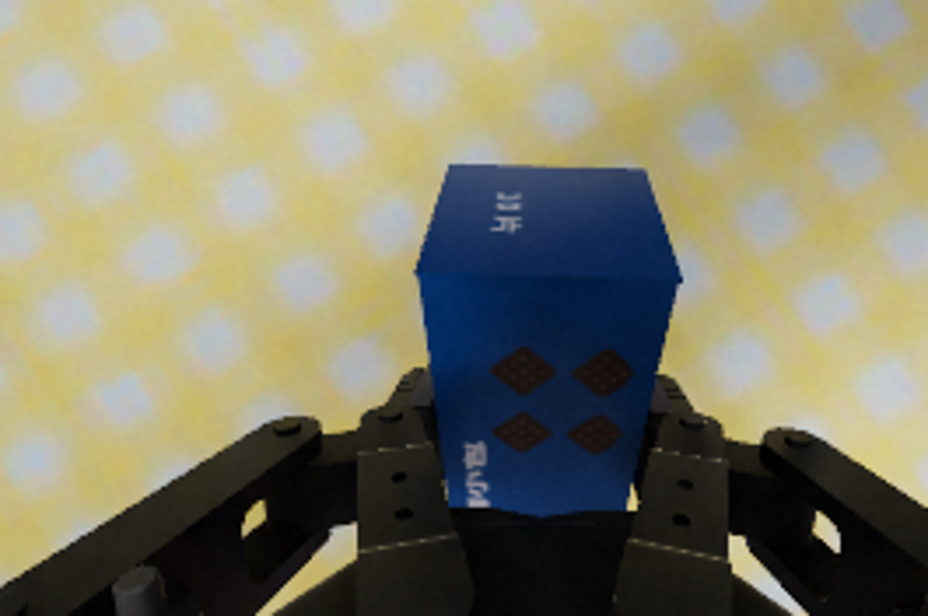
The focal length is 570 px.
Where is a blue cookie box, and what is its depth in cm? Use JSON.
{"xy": [565, 260], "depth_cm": 10.1}
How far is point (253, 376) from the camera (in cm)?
30.5
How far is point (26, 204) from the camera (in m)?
0.310
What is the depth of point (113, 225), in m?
0.309
